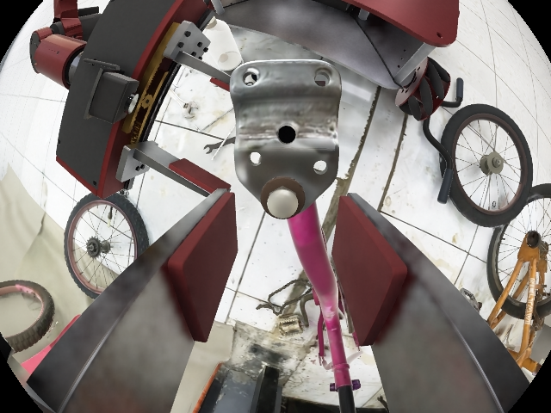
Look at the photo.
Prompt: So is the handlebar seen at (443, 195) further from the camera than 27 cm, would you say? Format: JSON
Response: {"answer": true}

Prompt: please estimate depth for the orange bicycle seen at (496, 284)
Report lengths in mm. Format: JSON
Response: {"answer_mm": 400}

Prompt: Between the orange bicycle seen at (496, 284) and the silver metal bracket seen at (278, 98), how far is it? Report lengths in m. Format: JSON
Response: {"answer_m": 0.850}

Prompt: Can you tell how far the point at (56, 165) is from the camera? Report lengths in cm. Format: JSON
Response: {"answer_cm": 63.3}

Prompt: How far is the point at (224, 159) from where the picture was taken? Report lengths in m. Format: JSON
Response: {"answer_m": 0.565}

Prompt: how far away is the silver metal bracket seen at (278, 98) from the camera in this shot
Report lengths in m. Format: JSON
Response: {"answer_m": 0.090}

